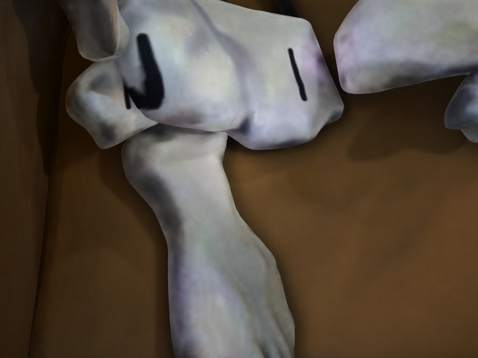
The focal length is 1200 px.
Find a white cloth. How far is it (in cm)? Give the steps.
Location: (202, 45)
Edges: (81, 73), (331, 75)
Span in pixels = √((331 − 81)² + (75 − 73)²) = 250 px
Actual span ≈ 14.0 cm
Distance from the camera = focal length × actual span / span in pixels = 1200 × 14.0 / 250 = 67.2 cm
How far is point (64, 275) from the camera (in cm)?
68.5
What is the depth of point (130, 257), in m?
0.682
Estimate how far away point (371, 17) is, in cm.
66.0
